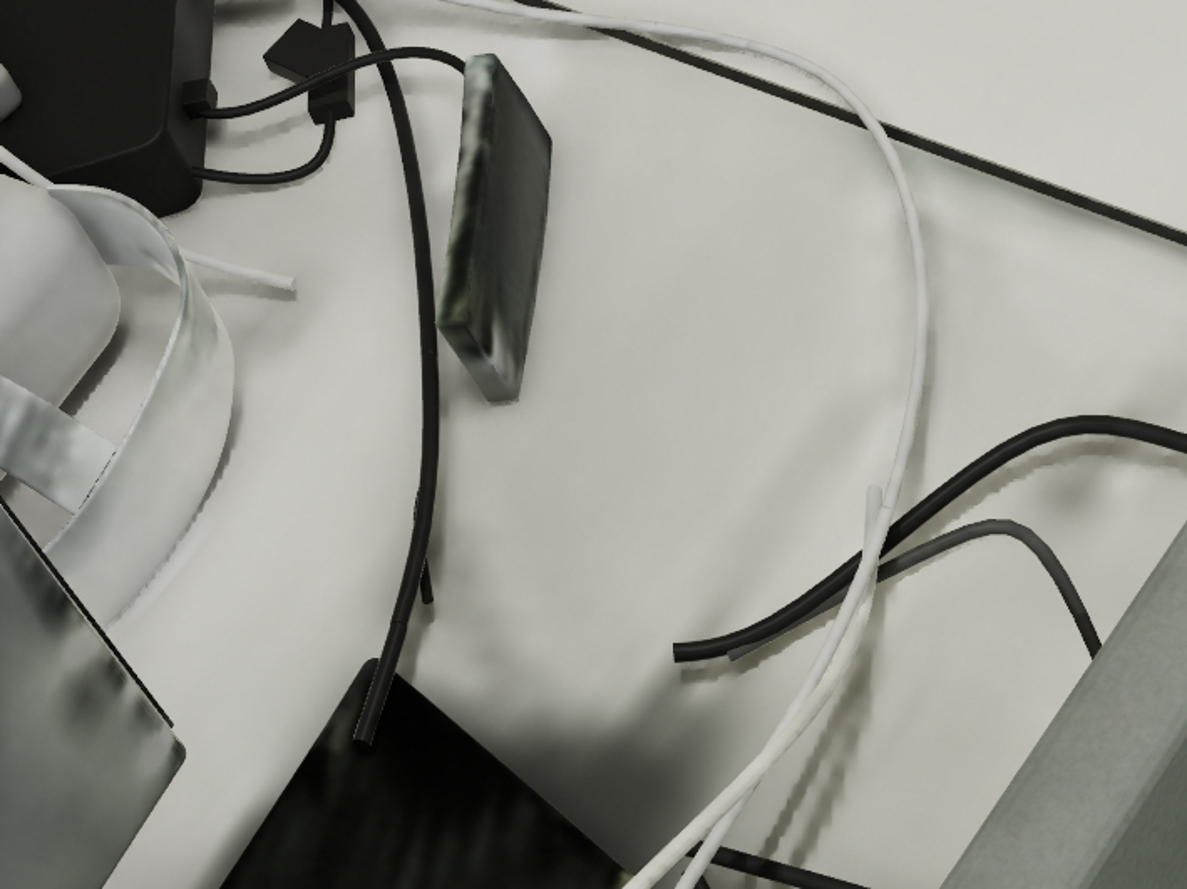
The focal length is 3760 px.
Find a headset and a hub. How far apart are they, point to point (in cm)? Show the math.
Headset: at (42, 260), depth ~ 131.3 cm
Hub: at (494, 113), depth ~ 133.2 cm
Difference across the image ~ 16.4 cm
Depth difference = 133.2 - 131.3 = 1.9 cm
Distance = sqrt(difference across the image**2 + depth difference**2) = sqrt(16.4**2 + 1.9**2) = 16.5 cm
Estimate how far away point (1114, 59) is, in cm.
134.0
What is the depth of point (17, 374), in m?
1.314
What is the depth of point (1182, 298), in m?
1.261
